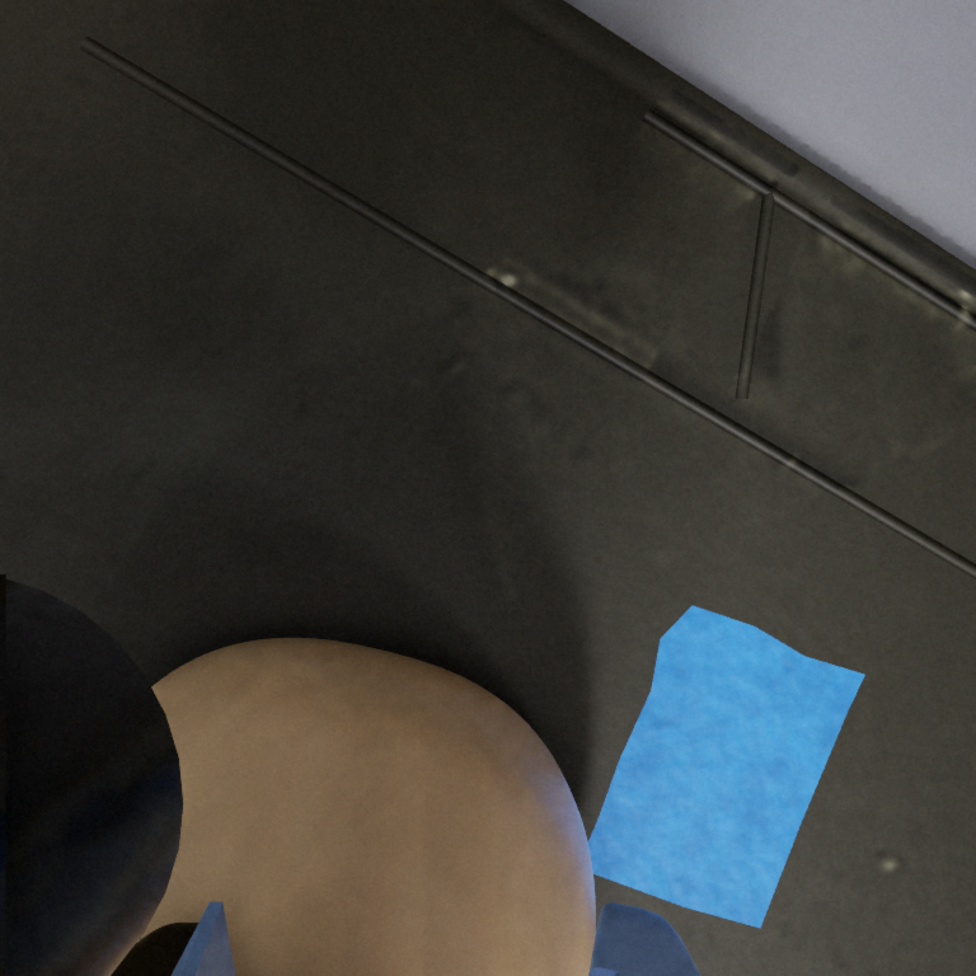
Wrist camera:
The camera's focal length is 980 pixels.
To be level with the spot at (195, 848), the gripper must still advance 0.7 in.
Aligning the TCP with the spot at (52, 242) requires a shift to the left.
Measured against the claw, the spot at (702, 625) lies right.
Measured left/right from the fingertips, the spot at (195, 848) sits 0.9 in left.
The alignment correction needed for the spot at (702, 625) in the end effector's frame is 1.8 in right and 0.9 in down.
